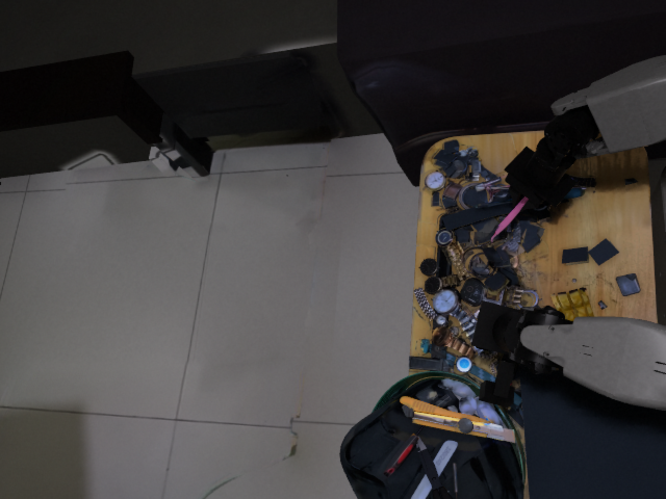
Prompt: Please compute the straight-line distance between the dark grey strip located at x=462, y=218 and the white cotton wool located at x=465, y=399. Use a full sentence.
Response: The Euclidean distance from the dark grey strip located at x=462, y=218 to the white cotton wool located at x=465, y=399 measures 0.346 metres.

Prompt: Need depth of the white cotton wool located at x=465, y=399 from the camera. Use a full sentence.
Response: The white cotton wool located at x=465, y=399 has a depth from the camera of 1.101 metres.

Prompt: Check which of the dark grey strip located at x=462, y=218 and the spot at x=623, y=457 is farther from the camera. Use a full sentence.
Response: Depth comparison of the dark grey strip located at x=462, y=218 and the spot at x=623, y=457: the farther is the dark grey strip located at x=462, y=218.

